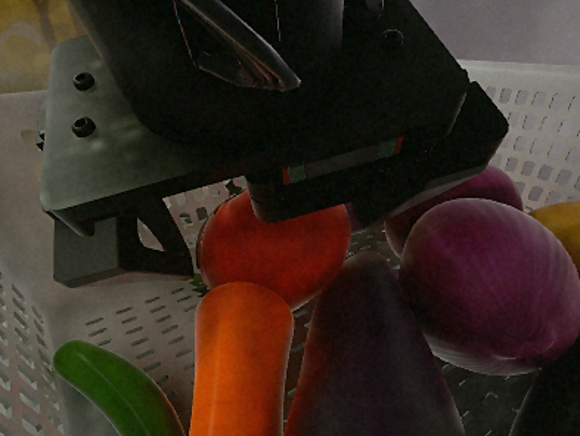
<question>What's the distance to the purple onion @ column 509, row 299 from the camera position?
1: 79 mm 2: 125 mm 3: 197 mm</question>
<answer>2</answer>
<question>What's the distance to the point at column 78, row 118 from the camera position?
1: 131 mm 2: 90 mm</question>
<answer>2</answer>
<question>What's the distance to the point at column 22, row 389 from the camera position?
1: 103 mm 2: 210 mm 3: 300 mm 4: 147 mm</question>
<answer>1</answer>
